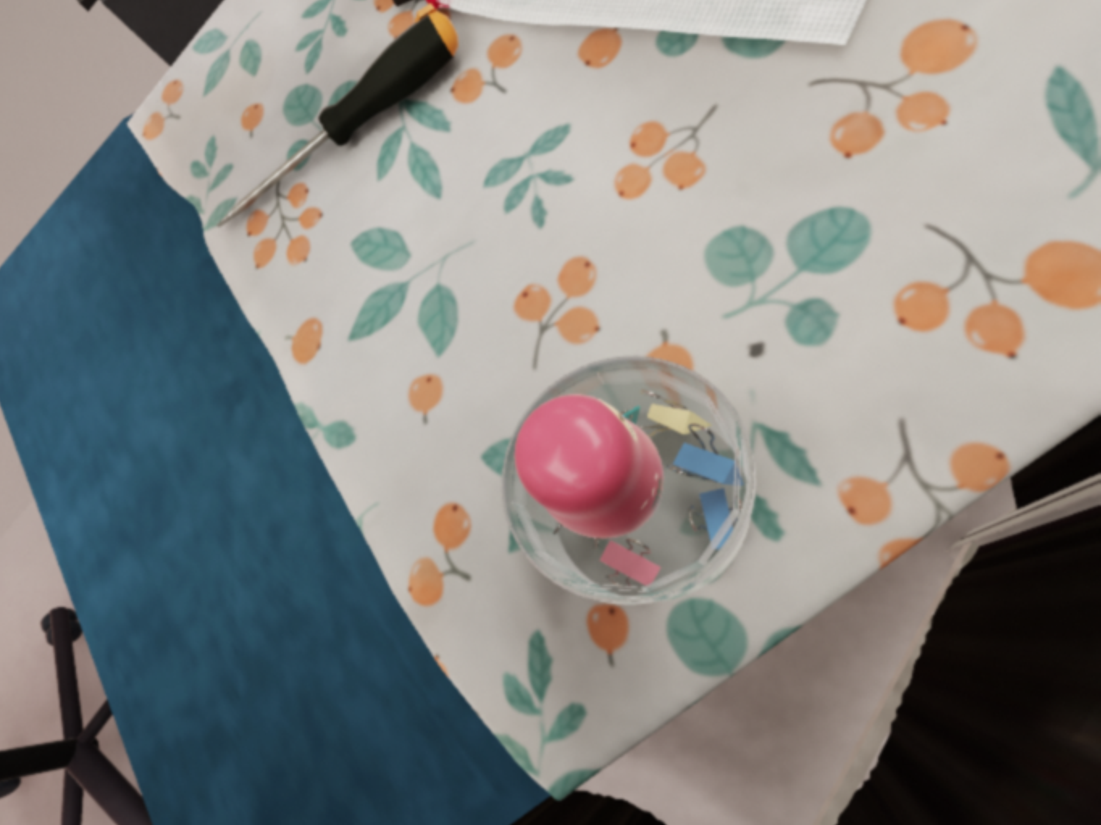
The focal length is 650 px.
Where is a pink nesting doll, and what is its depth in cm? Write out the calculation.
Pixel: (596, 498)
Edge pixels: (548, 511), (631, 423)
Span in pixels = √((631 - 548)² + (511 - 423)²) = 121 px
Actual span ≈ 3.5 cm
Depth = focal length × actual span / span in pixels = 650 × 3.5 / 121 = 18.8 cm
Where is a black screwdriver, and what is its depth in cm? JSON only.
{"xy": [385, 89], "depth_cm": 39.8}
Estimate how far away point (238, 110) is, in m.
0.479
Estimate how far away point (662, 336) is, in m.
0.325
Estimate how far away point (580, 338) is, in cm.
34.2
